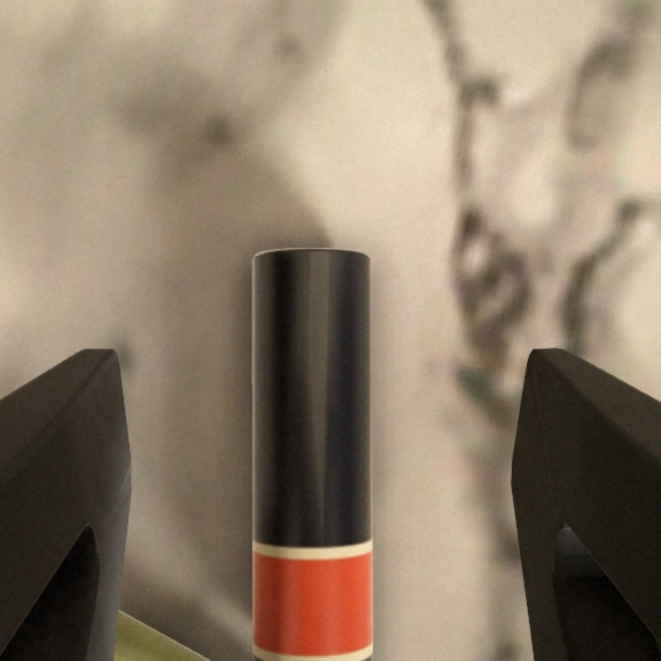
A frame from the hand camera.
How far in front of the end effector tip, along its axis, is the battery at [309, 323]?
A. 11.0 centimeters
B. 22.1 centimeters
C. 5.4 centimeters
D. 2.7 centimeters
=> D
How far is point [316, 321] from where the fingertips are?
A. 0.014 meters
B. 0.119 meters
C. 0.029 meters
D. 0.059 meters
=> C
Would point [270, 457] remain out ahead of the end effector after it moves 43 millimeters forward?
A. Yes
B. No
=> B
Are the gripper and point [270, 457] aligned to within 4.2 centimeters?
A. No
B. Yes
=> B
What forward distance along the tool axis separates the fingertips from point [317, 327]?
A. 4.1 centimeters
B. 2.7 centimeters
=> B
